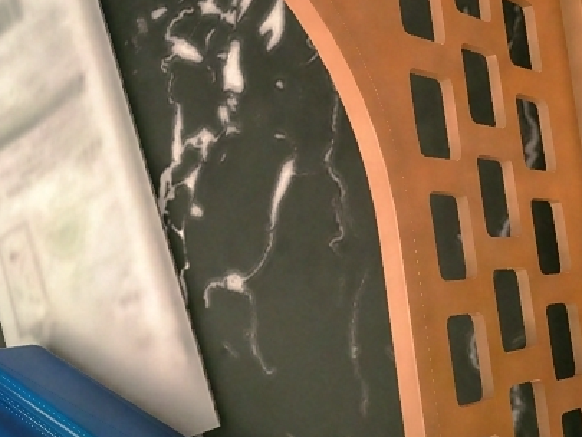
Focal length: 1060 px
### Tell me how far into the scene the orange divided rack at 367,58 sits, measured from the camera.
16.7 centimetres

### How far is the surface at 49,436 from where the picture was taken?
30.0 centimetres

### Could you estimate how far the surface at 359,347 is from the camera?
27.4 centimetres

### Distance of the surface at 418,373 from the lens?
16.3 centimetres

